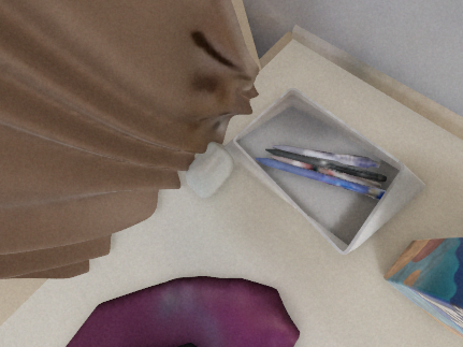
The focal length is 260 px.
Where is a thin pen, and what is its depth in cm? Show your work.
Pixel: (279, 159)
Endpoints: (269, 155), (381, 186)
Apparent size = √((381 − 269)² + (186 − 155)²) = 116 px
Actual size ≈ 14.2 cm
Depth = focal length × actual size ÷ apparent size = 260 × 14.2 ÷ 116 = 31.8 cm
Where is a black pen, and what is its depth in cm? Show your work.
Pixel: (352, 170)
Endpoints: (265, 149), (386, 179)
Apparent size = √((386 − 265)² + (179 − 149)²) = 125 px
Actual size ≈ 15.3 cm
Depth = focal length × actual size ÷ apparent size = 260 × 15.3 ÷ 125 = 31.8 cm
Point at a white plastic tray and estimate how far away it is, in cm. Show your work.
Pixel: (328, 213)
Endpoints: (261, 113), (386, 221)
Apparent size = √((386 − 261)² + (221 − 113)²) = 165 px
Actual size ≈ 19.2 cm
Depth = focal length × actual size ÷ apparent size = 260 × 19.2 ÷ 165 = 30.3 cm
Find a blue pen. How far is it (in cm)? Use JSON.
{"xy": [277, 164], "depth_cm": 33.5}
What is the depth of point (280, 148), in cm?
34.5
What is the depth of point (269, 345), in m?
0.261
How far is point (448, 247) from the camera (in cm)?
19.7
